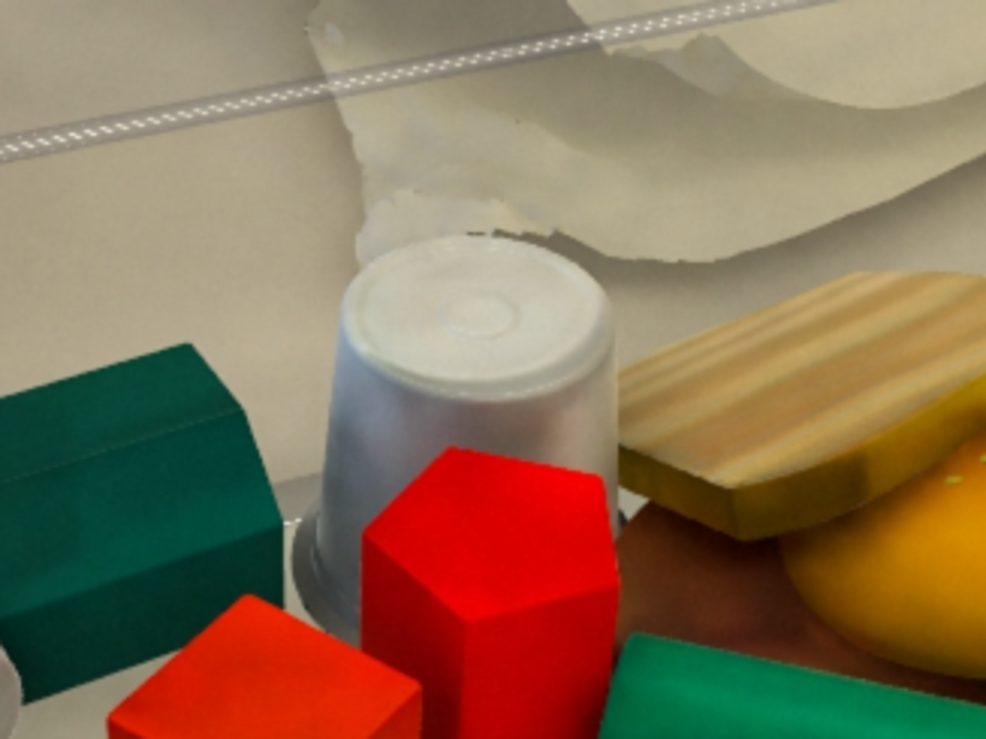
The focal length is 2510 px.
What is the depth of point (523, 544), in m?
0.302
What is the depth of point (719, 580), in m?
0.350
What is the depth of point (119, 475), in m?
0.317
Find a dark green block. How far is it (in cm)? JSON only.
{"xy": [122, 499], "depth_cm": 31.7}
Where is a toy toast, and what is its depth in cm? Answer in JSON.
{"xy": [878, 372], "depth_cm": 35.9}
